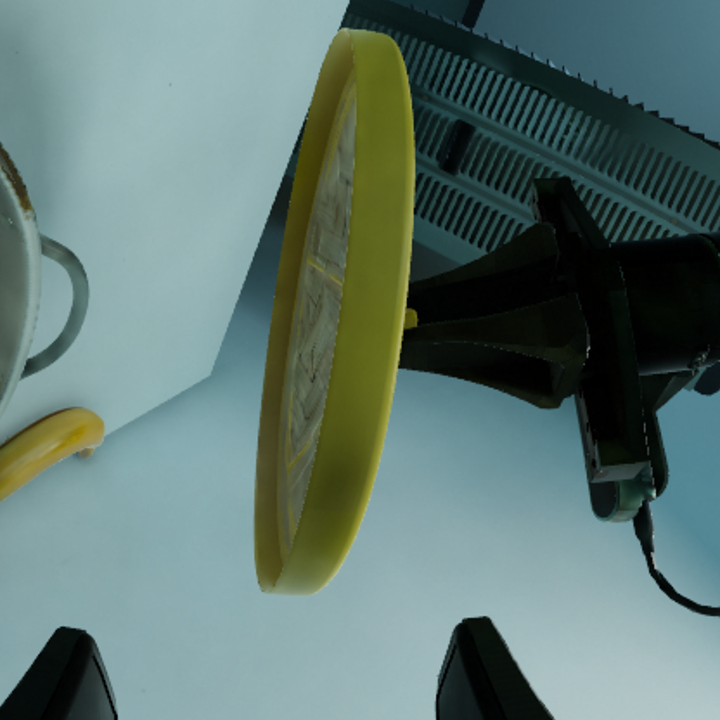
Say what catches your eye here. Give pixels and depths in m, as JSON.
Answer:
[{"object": "yellow rimmed lid", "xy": [355, 236], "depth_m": 0.141}, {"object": "yellow banana", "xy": [64, 435], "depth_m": 0.481}]

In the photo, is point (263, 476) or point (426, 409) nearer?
point (263, 476)

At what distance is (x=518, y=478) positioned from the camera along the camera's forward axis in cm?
87.3

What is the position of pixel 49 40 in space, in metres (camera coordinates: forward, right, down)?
(0.282, -0.171, -0.171)

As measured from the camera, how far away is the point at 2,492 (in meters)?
0.433

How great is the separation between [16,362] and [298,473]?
0.165 metres

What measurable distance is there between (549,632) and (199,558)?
1.247 ft

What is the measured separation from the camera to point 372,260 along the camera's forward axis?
0.142 meters

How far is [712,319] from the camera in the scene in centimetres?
22.6

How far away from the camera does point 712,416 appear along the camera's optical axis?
1.407m

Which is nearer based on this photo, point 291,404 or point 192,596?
point 291,404

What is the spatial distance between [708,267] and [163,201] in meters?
0.404

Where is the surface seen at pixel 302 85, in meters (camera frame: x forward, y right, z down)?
(0.574, -0.055, -0.269)

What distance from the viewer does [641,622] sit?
694 millimetres

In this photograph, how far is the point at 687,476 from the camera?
1078 mm

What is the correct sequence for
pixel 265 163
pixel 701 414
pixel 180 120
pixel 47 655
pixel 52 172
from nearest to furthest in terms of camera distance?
pixel 47 655, pixel 52 172, pixel 180 120, pixel 265 163, pixel 701 414

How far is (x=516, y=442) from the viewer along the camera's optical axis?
3.142ft

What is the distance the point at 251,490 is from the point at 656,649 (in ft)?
1.707
